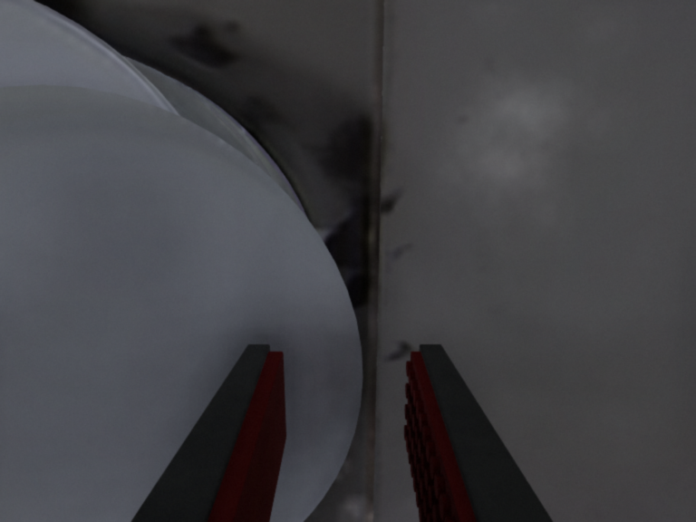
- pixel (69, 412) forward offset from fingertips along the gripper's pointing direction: 1.3 cm.
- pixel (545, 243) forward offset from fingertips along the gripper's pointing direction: 4.8 cm.
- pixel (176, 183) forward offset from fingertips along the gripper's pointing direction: 1.4 cm.
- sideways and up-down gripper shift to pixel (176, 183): 3.7 cm to the left, then 4.5 cm up.
